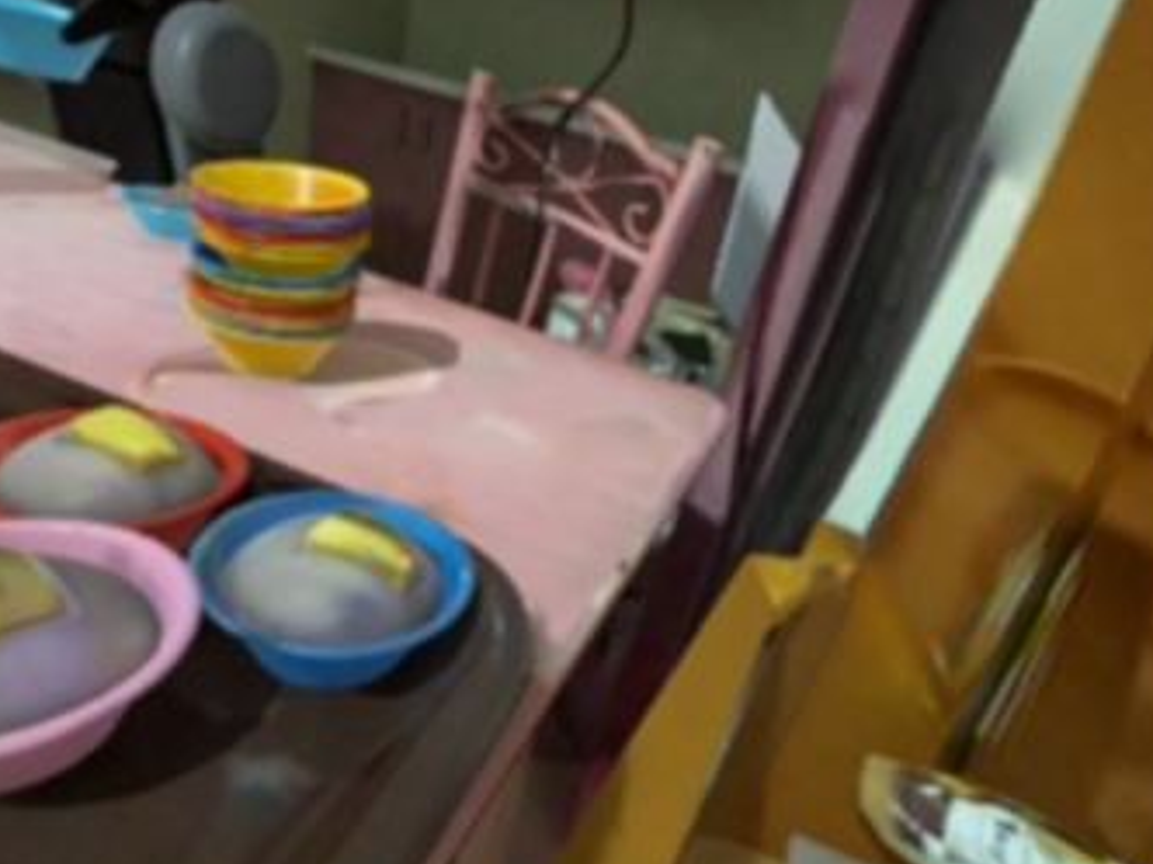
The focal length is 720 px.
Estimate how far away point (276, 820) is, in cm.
16.4
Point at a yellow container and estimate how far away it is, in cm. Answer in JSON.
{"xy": [279, 182], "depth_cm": 36.9}
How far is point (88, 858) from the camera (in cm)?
14.8
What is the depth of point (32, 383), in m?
0.26
